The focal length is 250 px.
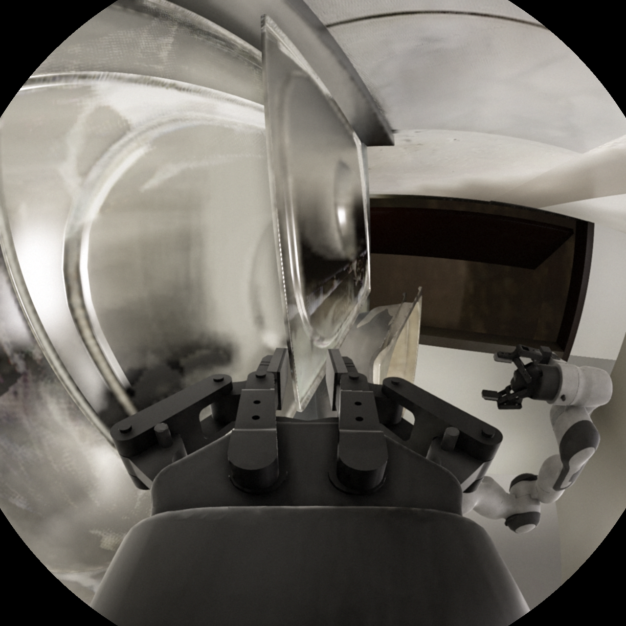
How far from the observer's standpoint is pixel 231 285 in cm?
12.9

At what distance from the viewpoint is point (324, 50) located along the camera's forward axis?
0.137m

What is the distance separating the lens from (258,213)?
0.467 ft

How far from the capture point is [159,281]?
0.278 ft

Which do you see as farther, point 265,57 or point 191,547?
point 265,57

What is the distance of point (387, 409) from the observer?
0.103 meters

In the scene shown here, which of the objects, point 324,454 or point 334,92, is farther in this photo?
point 334,92

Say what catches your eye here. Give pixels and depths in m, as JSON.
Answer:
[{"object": "small rectangular lid", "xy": [310, 263], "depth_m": 0.158}]

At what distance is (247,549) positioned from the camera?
17mm

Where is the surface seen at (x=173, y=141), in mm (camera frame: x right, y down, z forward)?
(-56, -68, 74)

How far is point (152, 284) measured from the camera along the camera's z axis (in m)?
0.082

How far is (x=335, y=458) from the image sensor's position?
0.204 ft

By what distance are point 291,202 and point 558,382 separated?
558 mm

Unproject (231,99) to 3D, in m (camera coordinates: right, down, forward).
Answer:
(-0.044, -0.116, 0.098)

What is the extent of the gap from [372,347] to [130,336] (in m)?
0.283

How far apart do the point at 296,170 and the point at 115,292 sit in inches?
4.53

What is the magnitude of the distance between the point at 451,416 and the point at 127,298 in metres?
0.122

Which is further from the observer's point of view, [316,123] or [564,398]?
[564,398]
